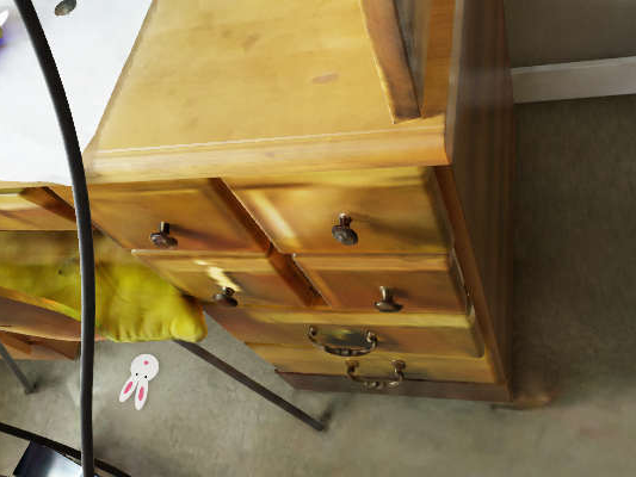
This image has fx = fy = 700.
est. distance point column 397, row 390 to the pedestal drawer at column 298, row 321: 348 mm
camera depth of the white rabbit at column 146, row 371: 1350 mm
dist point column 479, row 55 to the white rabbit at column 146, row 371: 915 mm
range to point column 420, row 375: 1043 mm
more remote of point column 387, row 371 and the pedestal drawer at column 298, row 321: Point column 387, row 371
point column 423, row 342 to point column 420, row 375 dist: 194 mm
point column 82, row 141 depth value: 565 mm
